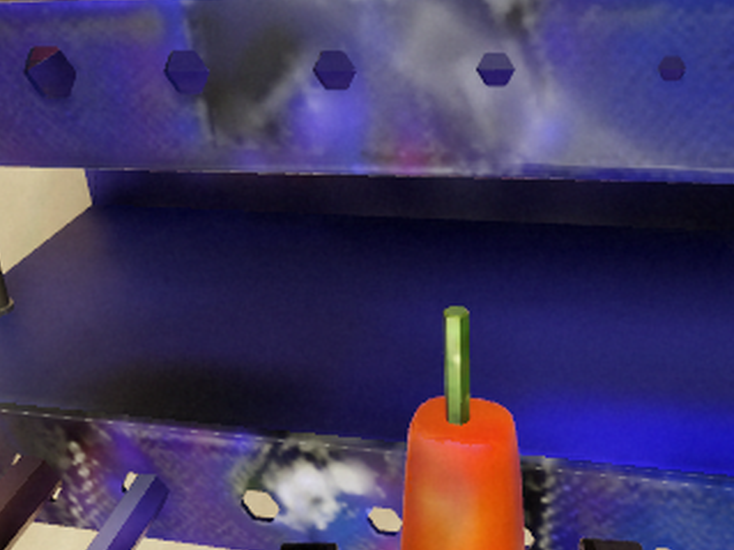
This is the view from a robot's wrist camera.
Guess how far the surface at <127, 539> is from the lens. Answer: 17.1 cm
Guess how far the surface at <378, 466> is from the lens. Answer: 16.6 cm
Guess how far the surface at <245, 231> is from the lens. Answer: 23.8 cm
